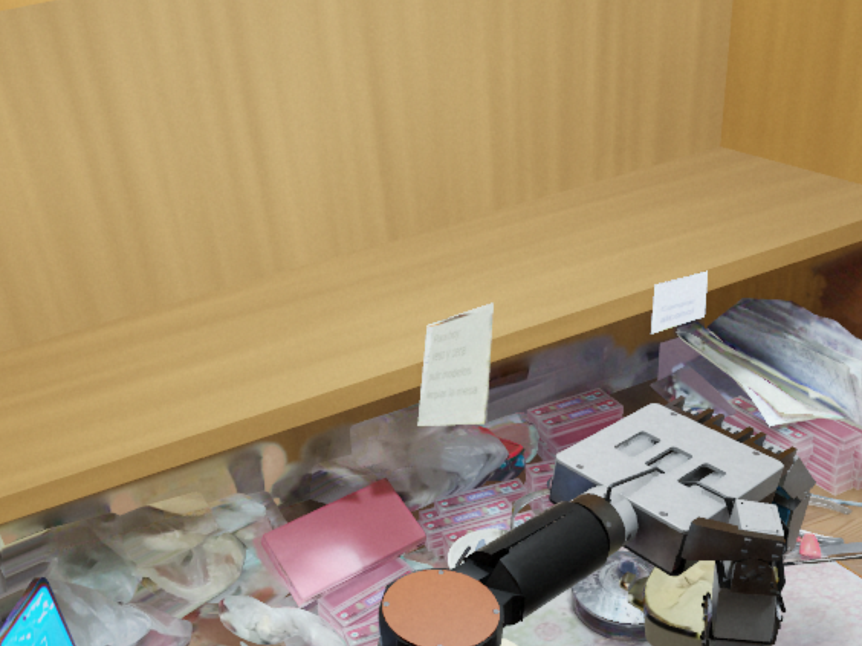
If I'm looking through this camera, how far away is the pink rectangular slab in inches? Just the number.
33.5

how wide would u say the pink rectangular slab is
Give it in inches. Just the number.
3.1

